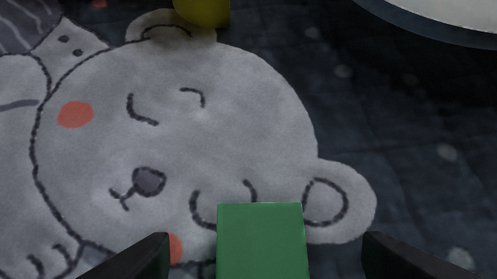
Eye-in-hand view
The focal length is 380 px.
**What is the two-direction offset between the gripper axis and the spot at (382, 150)?**
right by 59 mm, up by 11 mm

**How far ahead along the tool axis is the spot at (382, 150) from the TCP?**
approximately 69 mm

**need to line up on the small green block at (263, 262), how much each way**
left by 0 mm, down by 8 mm

**Is the spot at (346, 89) left or right of the gripper, and by how much?**
right by 48 mm

